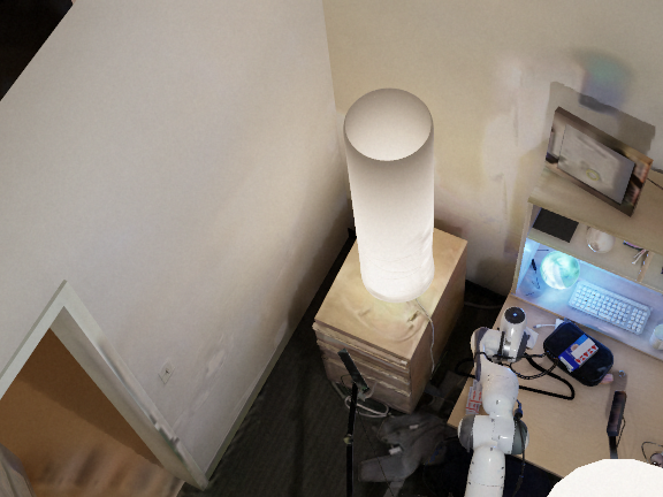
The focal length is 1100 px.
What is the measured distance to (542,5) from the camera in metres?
3.112

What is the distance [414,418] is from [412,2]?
1944mm

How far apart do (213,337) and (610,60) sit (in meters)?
1.720

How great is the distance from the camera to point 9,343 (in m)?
2.677

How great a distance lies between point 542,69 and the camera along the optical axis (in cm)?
336.6

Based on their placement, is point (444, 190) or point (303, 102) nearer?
point (303, 102)

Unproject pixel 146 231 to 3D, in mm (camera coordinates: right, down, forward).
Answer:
(-526, -47, 3127)

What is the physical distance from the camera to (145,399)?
11.881ft

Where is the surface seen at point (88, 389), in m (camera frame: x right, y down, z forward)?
(-1.087, 0.629, 4.904)

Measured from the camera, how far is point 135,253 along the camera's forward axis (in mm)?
3116

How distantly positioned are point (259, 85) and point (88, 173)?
35.50 inches

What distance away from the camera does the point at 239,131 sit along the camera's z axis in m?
3.450

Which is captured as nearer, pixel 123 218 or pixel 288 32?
pixel 123 218

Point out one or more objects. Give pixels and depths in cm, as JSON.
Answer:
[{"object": "white keyboard", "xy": [593, 299], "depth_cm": 409.7}, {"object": "white lamp", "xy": [391, 123], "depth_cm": 345.3}]

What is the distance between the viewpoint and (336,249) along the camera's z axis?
16.546 feet

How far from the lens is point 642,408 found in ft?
12.886

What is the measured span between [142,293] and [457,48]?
4.102ft

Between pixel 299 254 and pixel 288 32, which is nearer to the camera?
pixel 288 32
